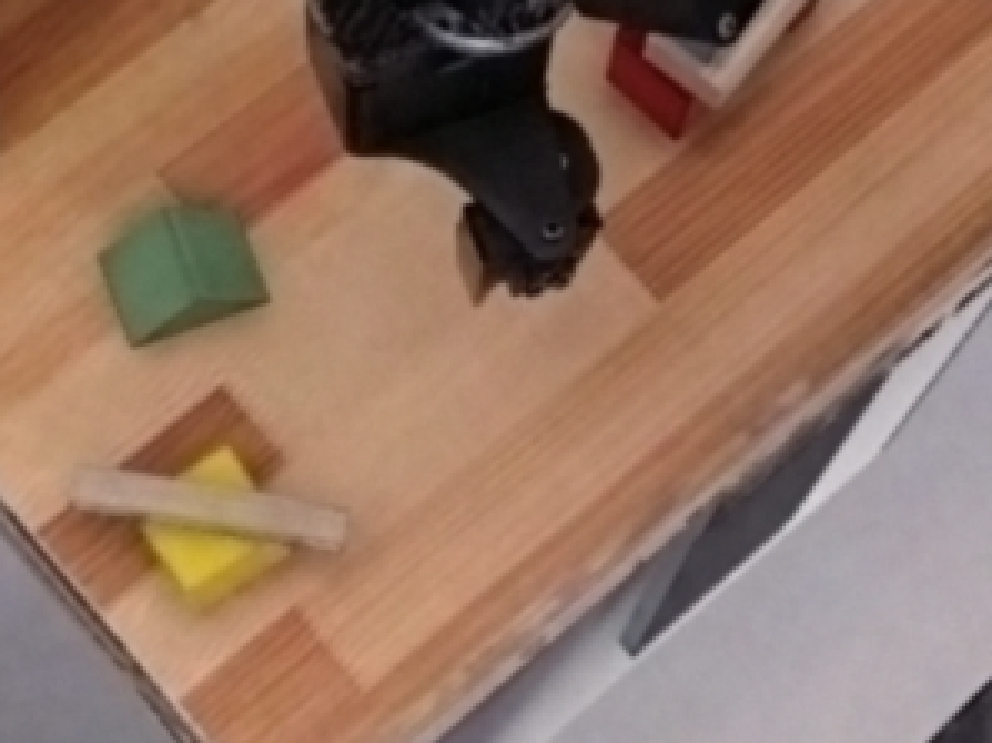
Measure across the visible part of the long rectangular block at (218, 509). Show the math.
Actual span ≈ 6.9 cm
Opposite edges: (70, 485), (345, 531)
Apparent span = √((345 - 70)² + (531 - 485)²) = 279 px
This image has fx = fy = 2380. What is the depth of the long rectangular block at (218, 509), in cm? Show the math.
Distance from the camera = focal length × actual span / apparent span = 2380 × 6.9 / 279 = 58.9 cm
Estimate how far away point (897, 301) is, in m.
0.671
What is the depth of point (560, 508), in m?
0.644
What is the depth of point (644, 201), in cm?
67.3
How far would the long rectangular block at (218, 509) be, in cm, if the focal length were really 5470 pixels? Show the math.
Distance from the camera = focal length × actual span / apparent span = 5470 × 6.9 / 279 = 135.3 cm
